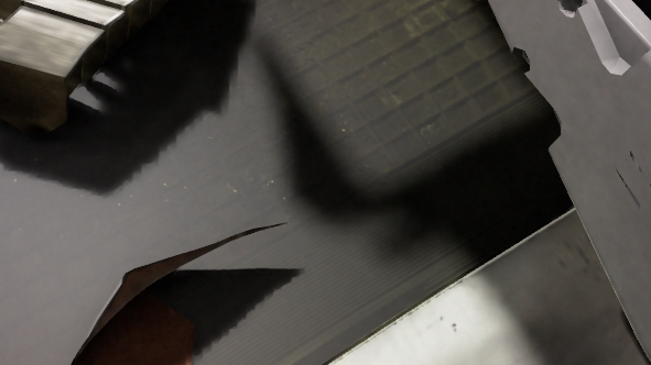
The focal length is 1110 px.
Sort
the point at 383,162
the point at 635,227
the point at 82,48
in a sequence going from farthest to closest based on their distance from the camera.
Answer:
the point at 383,162, the point at 82,48, the point at 635,227

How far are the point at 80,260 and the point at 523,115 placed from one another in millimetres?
236

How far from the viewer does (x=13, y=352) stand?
489mm

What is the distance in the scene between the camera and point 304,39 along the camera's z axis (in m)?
0.577

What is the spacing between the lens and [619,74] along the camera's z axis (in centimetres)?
25.3

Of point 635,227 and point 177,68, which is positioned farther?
point 177,68

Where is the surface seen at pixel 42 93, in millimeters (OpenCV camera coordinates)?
(-125, -39, 484)

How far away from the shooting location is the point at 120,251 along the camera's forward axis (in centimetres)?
51.5

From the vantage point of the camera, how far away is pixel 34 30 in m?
0.464

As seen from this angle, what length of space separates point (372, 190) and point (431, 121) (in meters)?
0.051

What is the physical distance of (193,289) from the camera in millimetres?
512

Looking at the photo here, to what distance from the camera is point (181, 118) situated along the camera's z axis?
0.548 m

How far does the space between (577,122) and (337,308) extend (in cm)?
26.1

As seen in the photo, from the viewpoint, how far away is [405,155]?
1.828 ft

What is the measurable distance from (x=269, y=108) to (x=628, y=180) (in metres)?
0.310

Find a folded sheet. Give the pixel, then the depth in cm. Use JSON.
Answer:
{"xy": [159, 334], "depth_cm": 50.1}

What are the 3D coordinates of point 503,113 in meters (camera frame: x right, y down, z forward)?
(0.092, -0.036, 0.575)

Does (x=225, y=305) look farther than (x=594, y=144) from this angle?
Yes
